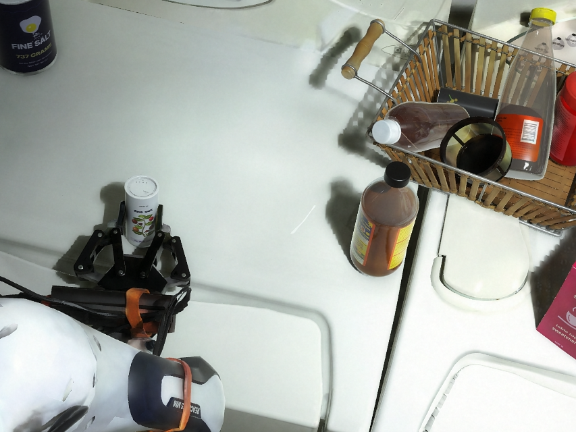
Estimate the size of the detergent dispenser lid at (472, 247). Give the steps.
Real size ≈ 11.7 cm
Endpoints: (440, 242), (528, 258)
Size in pixels = √((528 − 440)² + (258 − 242)²) = 89 px
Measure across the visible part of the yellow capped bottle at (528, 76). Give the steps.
Real size ≈ 23.9 cm
Endpoints: (517, 178), (537, 9)
Size in pixels = √((537 − 517)² + (178 − 9)²) = 170 px
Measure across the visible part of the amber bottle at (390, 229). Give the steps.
Real size ≈ 6.9 cm
Endpoints: (355, 220), (410, 235)
Size in pixels = √((410 − 355)² + (235 − 220)²) = 57 px
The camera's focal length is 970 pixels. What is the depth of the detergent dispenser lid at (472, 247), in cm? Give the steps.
Depth = focal length × real size ÷ size in pixels = 970 × 11.7 ÷ 89 = 127.5 cm
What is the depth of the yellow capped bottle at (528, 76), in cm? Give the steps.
Depth = focal length × real size ÷ size in pixels = 970 × 23.9 ÷ 170 = 136.4 cm
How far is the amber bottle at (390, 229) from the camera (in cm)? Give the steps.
Depth = focal length × real size ÷ size in pixels = 970 × 6.9 ÷ 57 = 117.4 cm
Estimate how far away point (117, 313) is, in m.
1.031
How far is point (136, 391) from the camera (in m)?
0.785
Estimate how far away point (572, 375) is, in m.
1.208
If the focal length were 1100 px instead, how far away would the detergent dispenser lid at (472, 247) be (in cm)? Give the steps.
Depth = focal length × real size ÷ size in pixels = 1100 × 11.7 ÷ 89 = 144.6 cm
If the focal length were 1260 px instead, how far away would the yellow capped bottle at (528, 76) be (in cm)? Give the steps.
Depth = focal length × real size ÷ size in pixels = 1260 × 23.9 ÷ 170 = 177.1 cm
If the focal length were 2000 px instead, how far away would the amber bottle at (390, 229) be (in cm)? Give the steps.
Depth = focal length × real size ÷ size in pixels = 2000 × 6.9 ÷ 57 = 242.1 cm
